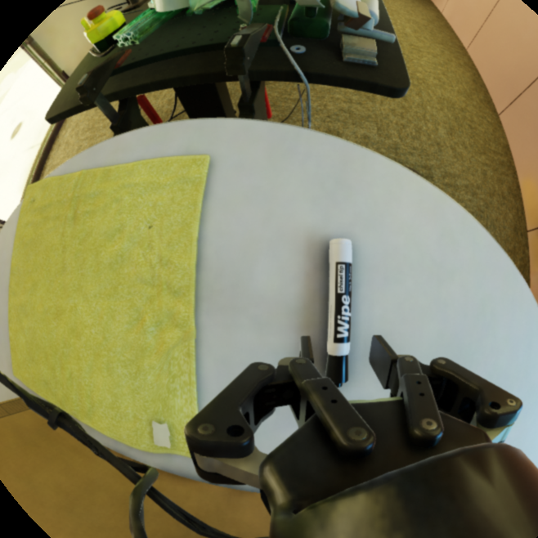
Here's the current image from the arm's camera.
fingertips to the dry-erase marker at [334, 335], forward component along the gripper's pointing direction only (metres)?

0.020 meters

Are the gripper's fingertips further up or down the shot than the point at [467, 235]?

down

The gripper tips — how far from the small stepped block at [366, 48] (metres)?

0.332 meters

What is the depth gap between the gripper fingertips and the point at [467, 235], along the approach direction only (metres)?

0.063 meters

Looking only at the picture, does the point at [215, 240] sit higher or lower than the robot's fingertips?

higher

